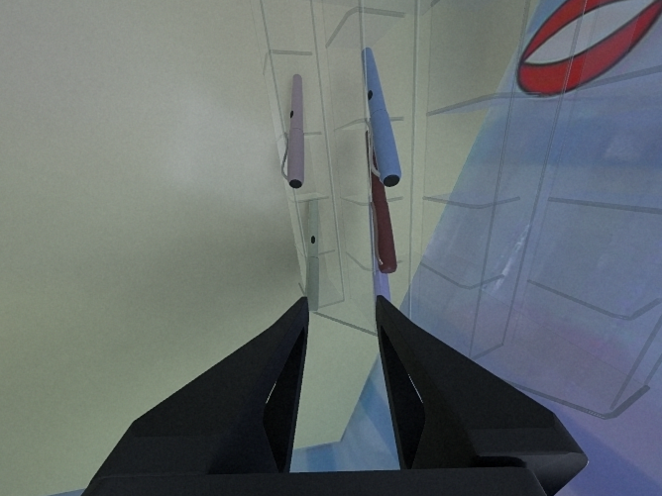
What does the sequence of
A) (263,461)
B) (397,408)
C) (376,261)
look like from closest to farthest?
(263,461) → (397,408) → (376,261)

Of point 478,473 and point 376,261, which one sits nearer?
point 478,473

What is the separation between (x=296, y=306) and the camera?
0.098m

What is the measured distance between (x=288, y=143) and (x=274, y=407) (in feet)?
0.588

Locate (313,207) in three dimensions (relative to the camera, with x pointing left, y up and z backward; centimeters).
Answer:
(1.9, 4.9, -26.3)

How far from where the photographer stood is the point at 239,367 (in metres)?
0.057

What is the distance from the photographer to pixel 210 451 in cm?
3.7

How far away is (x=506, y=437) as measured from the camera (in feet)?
0.117

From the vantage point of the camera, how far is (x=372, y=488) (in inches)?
1.27

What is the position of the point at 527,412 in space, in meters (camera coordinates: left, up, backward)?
(-0.037, -0.031, -0.039)

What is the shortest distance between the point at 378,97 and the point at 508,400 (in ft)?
0.569

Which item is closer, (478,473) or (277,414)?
(478,473)

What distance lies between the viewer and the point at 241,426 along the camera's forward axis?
45 mm

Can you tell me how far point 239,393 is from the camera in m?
0.049

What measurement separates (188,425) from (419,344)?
0.185ft

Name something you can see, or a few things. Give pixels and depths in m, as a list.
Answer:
- blue fountain pen (384,160): 0.127 m
- pinkish purple fountain pen (295,133): 0.187 m
- pale grey-green fountain pen (310,275): 0.227 m

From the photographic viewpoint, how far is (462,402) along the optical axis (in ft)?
0.140

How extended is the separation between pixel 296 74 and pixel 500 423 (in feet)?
0.940
